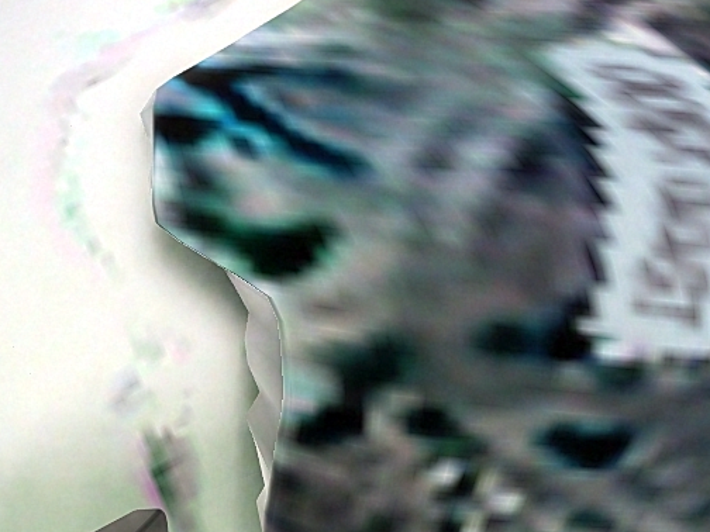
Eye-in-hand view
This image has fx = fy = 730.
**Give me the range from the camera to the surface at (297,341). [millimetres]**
~117 mm

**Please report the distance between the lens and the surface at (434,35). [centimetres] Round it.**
~14 cm

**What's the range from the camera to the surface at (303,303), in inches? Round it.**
~5 in

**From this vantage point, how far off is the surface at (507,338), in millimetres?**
~104 mm

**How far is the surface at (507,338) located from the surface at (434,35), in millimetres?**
~63 mm

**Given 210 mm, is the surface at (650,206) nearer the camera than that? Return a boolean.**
true

